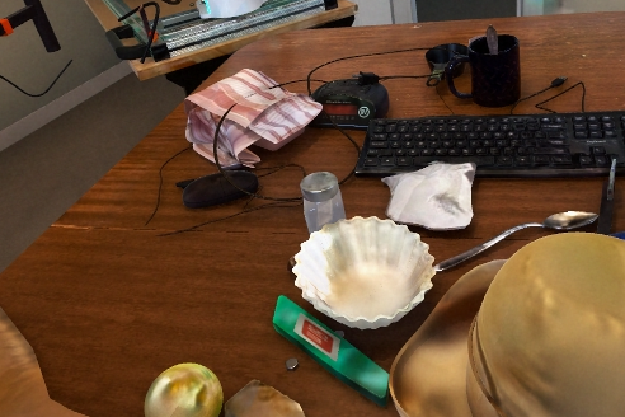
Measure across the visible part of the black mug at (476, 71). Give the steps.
True size ≈ 11.8 cm
Opposite edges: (446, 71), (520, 71)
Size in pixels = 520 - 446 = 74 px
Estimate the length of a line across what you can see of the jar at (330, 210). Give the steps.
True size ≈ 4.4 cm
Opposite edges: (305, 217), (344, 207)
Size in pixels = √((344 - 305)² + (217 - 207)²) = 40 px
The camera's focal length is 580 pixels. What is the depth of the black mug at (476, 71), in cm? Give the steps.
Depth = focal length × true size / size in pixels = 580 × 11.8 / 74 = 92.5 cm
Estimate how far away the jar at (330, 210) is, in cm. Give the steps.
Depth = focal length × true size / size in pixels = 580 × 4.4 / 40 = 63.8 cm
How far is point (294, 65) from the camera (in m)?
1.235
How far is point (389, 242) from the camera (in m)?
0.646
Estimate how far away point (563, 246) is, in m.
0.451
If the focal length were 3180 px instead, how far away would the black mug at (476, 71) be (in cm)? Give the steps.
Depth = focal length × true size / size in pixels = 3180 × 11.8 / 74 = 507.1 cm
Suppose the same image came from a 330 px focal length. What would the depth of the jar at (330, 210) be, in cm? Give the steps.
Depth = focal length × true size / size in pixels = 330 × 4.4 / 40 = 36.3 cm
